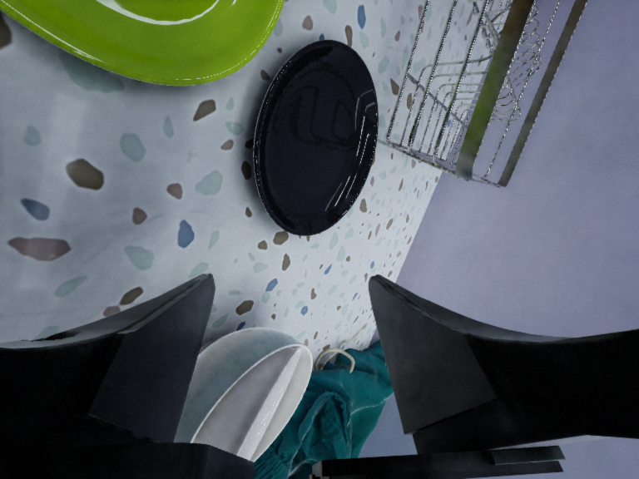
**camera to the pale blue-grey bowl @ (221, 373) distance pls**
I'd estimate 0.173 metres.

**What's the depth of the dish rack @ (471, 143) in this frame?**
The depth is 0.221 metres.

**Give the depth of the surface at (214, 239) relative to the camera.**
0.198 metres or so.

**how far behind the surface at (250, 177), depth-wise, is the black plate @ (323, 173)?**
Around 0.054 metres, I think.

